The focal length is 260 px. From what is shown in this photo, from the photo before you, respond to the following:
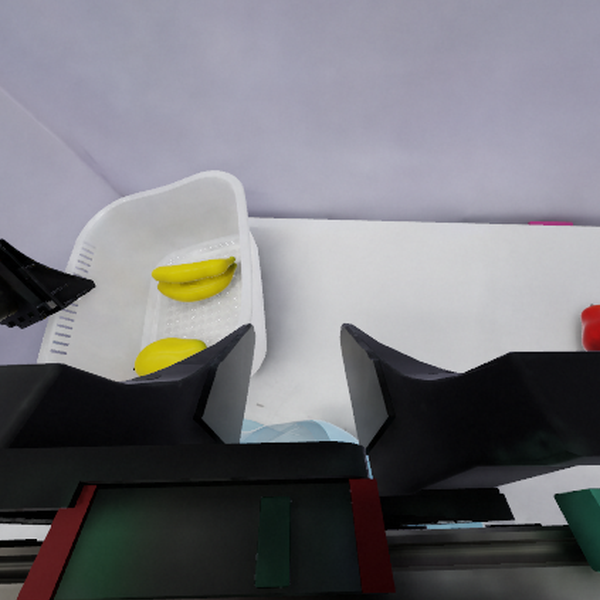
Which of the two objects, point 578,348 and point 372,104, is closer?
point 372,104

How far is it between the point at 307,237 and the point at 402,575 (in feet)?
1.65

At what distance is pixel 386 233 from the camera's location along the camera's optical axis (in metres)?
0.47

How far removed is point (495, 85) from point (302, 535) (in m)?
0.41

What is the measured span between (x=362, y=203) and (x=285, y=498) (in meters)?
0.49

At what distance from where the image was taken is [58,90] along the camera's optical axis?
38.7 centimetres

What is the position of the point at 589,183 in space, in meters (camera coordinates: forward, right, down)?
(0.342, 0.390, -0.158)

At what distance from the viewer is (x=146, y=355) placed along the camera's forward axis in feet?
1.33

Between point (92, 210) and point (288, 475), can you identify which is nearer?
point (288, 475)

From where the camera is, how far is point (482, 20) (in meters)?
0.23

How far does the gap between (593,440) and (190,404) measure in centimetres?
7.9

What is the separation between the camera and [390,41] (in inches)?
9.99

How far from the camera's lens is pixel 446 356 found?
1.201 feet

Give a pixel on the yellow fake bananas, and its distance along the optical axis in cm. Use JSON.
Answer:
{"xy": [182, 282], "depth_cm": 48.0}

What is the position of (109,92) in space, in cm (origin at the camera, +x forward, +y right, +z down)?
(37.3, -27.4, -30.3)

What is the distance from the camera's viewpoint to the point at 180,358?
0.40m

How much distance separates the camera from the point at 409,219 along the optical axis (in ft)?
1.56

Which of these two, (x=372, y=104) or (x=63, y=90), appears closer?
(x=372, y=104)
